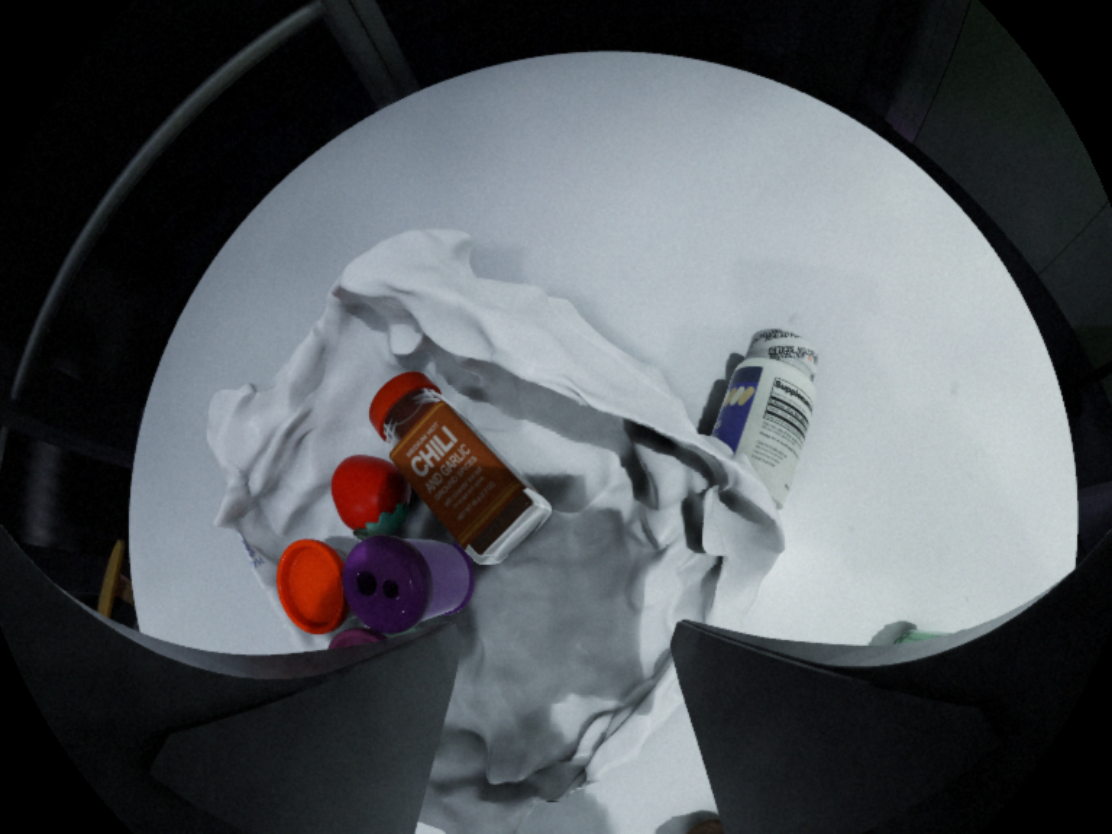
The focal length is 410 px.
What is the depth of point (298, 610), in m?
0.175
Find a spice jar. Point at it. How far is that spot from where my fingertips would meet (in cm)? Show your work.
Where the fingertips would meet: at (566, 637), depth ≈ 9.9 cm
Spice jar: at (510, 514), depth ≈ 17.7 cm
Forward = object depth − fingertip depth = 17.7 − 9.9 = 7.8 cm
Right of the fingertips ≈ -2.3 cm
Down from the fingertips ≈ -1.6 cm
Straight-line distance = √(forward² + right² + down²) = √(7.8² + (-2.3)² + (-1.6)²) = 8.3 cm
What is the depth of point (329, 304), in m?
0.200
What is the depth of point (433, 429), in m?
0.195
